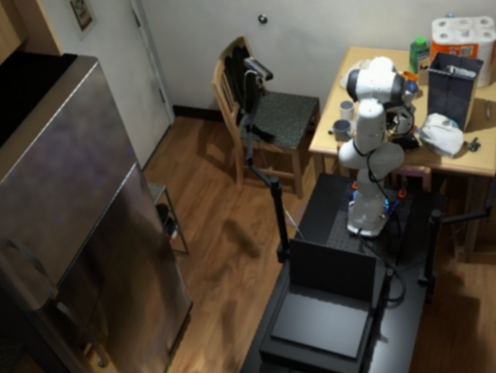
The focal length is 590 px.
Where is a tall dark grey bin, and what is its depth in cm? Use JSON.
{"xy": [443, 96], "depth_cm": 280.3}
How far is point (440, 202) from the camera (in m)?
2.64
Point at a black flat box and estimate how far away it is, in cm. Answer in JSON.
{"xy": [349, 369], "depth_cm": 208.2}
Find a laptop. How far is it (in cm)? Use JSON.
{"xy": [316, 296], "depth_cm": 227.5}
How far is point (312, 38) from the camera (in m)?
3.59
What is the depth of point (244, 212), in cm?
377.5
